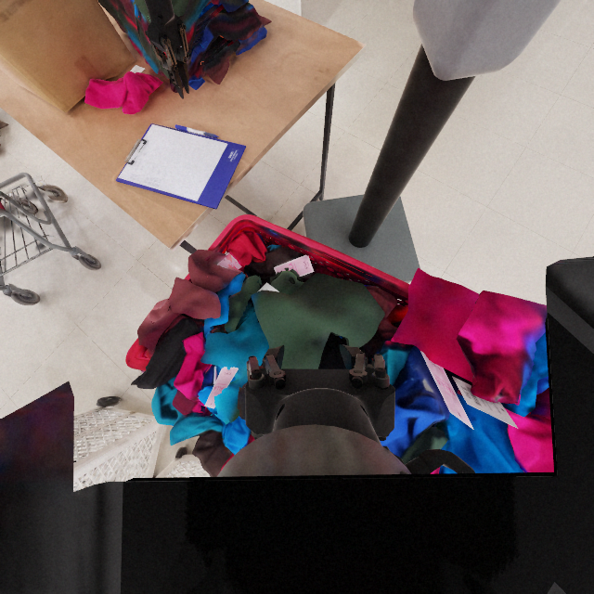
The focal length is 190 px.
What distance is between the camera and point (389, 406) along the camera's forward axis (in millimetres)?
110

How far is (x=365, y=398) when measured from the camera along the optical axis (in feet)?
0.349

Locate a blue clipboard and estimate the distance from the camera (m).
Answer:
(196, 175), 0.580 m

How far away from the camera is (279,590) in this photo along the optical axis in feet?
0.045

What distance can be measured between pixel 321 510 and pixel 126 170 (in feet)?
2.932

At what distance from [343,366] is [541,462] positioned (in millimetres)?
248

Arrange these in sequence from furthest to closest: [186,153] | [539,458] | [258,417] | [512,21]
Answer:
[186,153] → [512,21] → [539,458] → [258,417]

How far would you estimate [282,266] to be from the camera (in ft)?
1.637

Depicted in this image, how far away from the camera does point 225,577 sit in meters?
0.014

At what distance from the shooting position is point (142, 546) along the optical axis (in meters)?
0.014

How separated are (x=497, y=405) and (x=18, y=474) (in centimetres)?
38.9

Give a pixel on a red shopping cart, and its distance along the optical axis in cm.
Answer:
(384, 280), 39.3 cm

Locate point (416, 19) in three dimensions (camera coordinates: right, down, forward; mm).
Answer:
(231, -536, 372)

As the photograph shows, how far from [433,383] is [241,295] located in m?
0.381

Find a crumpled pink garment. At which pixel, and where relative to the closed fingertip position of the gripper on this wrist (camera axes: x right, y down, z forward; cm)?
(130, 87), offset (-54.8, -72.6, 37.6)

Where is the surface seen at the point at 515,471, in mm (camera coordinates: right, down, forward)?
(264, 210, 232)

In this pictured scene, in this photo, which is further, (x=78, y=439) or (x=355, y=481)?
(x=78, y=439)

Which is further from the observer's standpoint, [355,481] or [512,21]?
[512,21]

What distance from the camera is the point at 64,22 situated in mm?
563

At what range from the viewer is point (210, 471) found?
0.336 m

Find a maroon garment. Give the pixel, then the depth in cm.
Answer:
[187, 301], 40.8 cm

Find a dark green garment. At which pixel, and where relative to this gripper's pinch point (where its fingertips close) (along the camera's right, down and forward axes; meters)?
[321, 297], offset (0.026, -0.060, 0.110)
